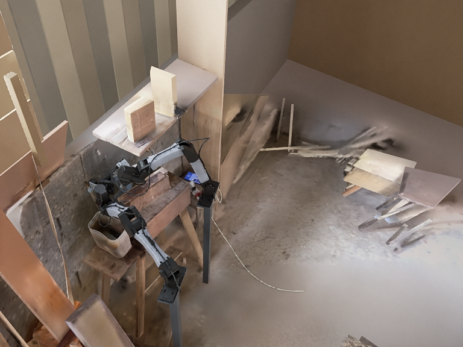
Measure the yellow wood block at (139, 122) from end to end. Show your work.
Physical size ~ 21.6 cm
Endpoints: (138, 98), (141, 138)
Apparent size = sqrt((141 - 138)**2 + (138 - 98)**2) = 40 px
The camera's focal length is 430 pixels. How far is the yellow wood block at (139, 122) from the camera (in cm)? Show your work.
Distance = focal length * physical size / apparent size = 430 * 21.6 / 40 = 232.2 cm
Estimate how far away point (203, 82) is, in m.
2.699
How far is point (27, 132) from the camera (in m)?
1.850
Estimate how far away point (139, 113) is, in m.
2.183
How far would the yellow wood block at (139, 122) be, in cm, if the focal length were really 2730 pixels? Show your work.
Distance = focal length * physical size / apparent size = 2730 * 21.6 / 40 = 1474.2 cm
